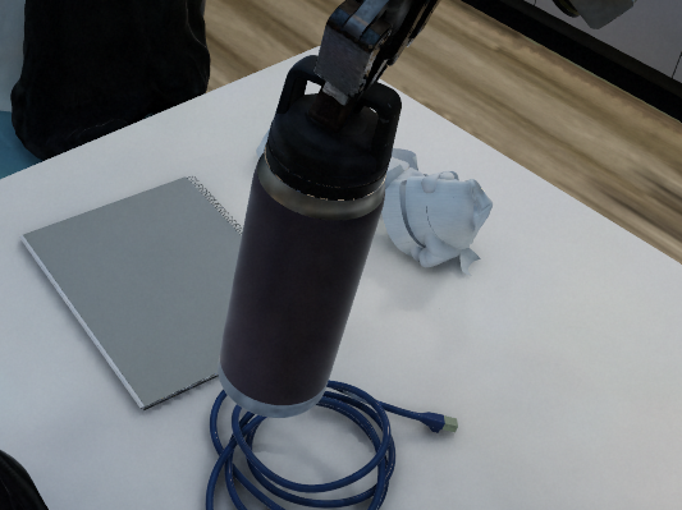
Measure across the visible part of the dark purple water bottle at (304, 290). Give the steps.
Actual span ~ 8.3 cm
Opposite edges: (234, 272), (353, 303)
Span in the image = sqrt((353 - 234)**2 + (303 - 272)**2) = 123 px
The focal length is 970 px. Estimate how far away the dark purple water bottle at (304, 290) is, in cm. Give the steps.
Distance = focal length * actual span / span in the image = 970 * 8.3 / 123 = 65.5 cm
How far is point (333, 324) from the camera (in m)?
0.661
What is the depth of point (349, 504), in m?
0.802
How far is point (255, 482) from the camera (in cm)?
83.0
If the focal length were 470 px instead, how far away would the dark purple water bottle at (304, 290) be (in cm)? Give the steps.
Distance = focal length * actual span / span in the image = 470 * 8.3 / 123 = 31.7 cm
